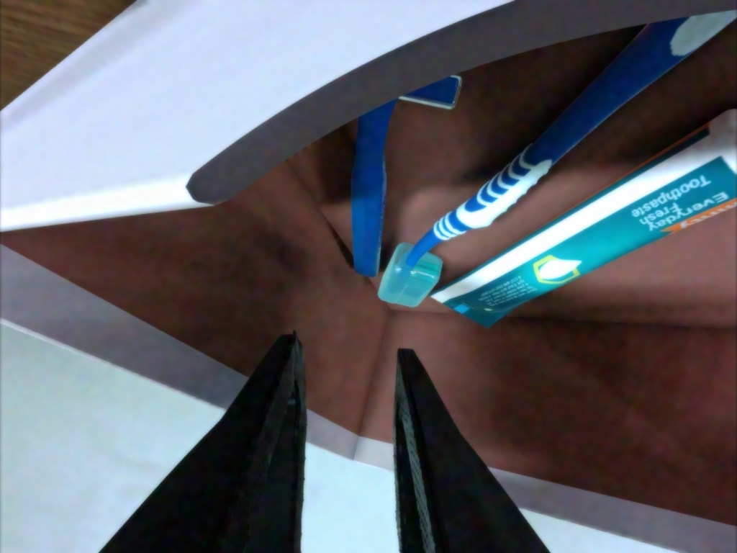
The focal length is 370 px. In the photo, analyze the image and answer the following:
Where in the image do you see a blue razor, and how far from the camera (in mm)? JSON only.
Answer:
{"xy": [366, 250], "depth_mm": 155}

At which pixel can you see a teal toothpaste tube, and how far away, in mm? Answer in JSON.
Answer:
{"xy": [649, 215], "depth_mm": 99}

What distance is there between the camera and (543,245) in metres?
0.128

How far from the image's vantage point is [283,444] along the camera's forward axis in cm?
9.0

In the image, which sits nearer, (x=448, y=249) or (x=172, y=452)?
(x=448, y=249)

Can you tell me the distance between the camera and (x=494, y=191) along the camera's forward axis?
0.117 metres

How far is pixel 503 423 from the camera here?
17.7cm

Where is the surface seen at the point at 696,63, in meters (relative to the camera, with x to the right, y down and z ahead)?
(0.074, -0.048, 0.084)

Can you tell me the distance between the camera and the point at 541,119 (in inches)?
4.10

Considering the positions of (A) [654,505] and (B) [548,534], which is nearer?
(A) [654,505]

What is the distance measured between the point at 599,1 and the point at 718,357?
0.207 metres

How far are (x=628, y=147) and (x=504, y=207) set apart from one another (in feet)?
0.118

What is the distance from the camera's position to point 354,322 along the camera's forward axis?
0.643ft

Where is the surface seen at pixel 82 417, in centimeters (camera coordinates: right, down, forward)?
(-20.4, 10.0, 26.4)

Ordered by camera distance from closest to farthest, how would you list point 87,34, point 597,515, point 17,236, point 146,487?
point 17,236
point 87,34
point 597,515
point 146,487

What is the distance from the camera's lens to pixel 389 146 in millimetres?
126

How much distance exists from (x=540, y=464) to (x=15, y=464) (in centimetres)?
32.6

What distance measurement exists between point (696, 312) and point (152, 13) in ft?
0.691

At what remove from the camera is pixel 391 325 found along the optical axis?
0.232m
